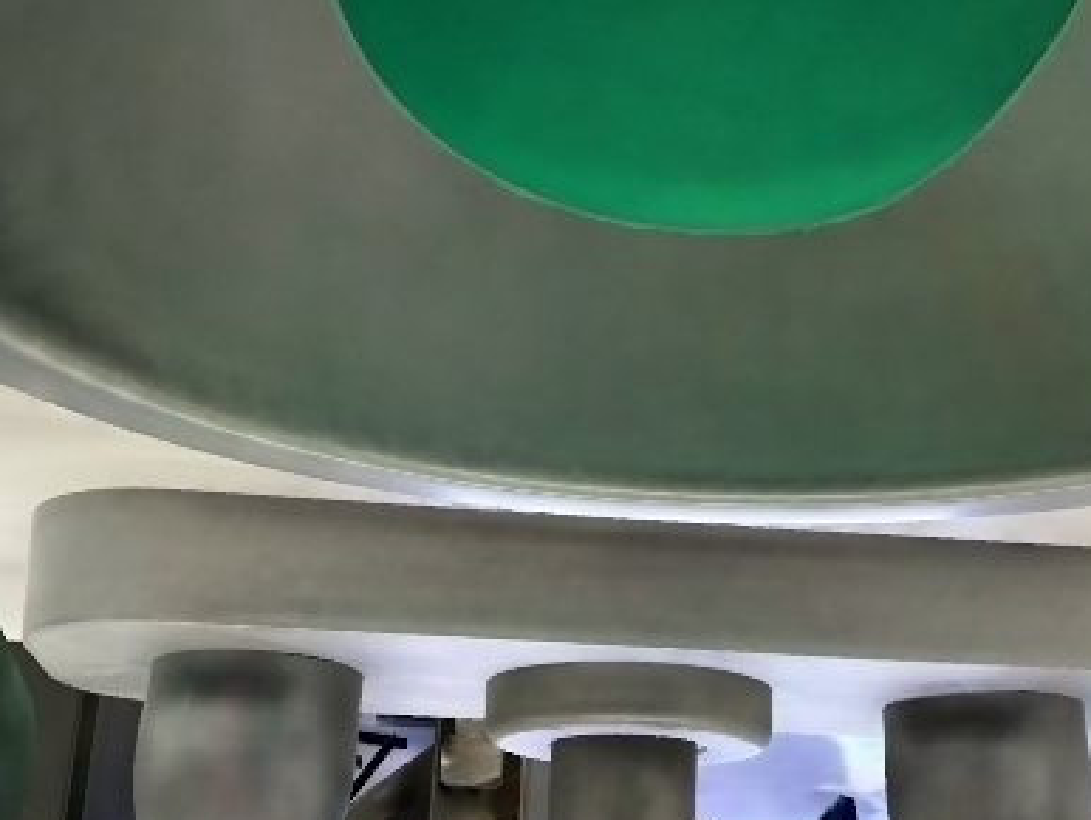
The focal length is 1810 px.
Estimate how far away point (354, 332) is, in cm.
19.6
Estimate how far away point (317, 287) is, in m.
0.19
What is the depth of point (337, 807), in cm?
22.9
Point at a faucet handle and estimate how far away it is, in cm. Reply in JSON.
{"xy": [258, 767], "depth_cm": 22.1}
